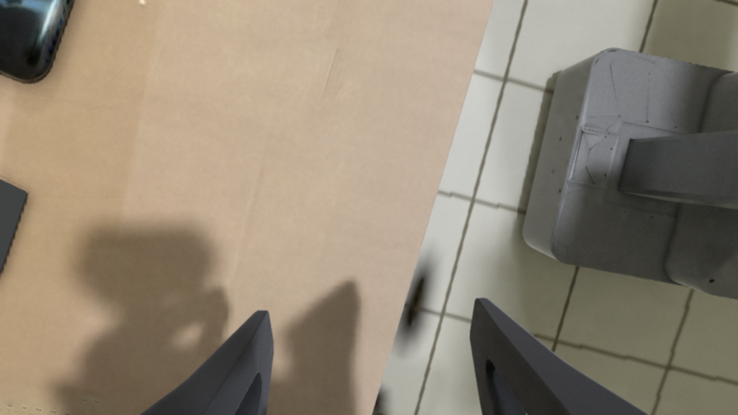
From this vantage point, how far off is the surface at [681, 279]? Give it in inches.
39.2 in
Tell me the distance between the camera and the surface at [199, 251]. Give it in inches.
7.8 in
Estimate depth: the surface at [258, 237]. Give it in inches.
7.7 in
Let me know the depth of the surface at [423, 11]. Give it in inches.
7.4 in
